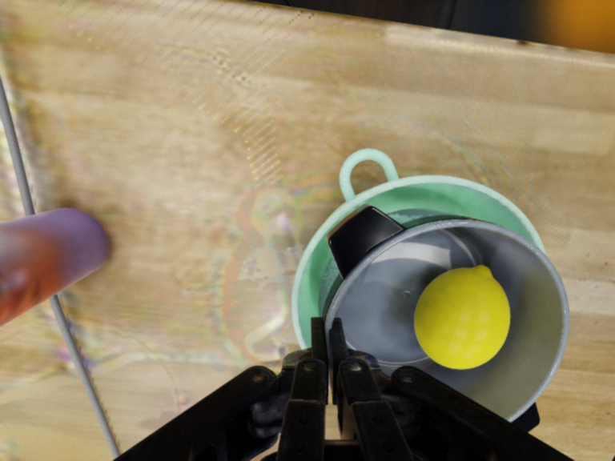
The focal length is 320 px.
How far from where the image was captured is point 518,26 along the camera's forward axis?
880 millimetres

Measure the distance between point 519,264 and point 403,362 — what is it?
0.101 metres

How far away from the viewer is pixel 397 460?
0.080m

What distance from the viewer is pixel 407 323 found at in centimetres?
21.8

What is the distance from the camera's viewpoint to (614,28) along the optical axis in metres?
0.883

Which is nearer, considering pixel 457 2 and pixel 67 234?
pixel 67 234

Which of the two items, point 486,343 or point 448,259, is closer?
point 486,343

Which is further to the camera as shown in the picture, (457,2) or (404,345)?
(457,2)

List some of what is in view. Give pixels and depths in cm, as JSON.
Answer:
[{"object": "yellow lemon", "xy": [472, 310], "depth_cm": 16.8}, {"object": "grey cable", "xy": [62, 318], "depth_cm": 24.8}]

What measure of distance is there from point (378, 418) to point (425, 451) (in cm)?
3.6

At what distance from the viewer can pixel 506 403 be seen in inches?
6.95

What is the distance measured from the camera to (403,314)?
0.217 meters

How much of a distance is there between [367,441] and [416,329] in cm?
11.7

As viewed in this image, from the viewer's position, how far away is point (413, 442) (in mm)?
115

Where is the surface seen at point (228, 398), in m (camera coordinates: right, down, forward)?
(-0.026, 0.055, 0.105)

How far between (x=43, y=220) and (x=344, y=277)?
0.187 meters

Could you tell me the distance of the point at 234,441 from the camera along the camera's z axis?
0.113 m

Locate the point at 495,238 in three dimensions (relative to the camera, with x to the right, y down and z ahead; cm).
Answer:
(10.2, 0.5, 17.4)
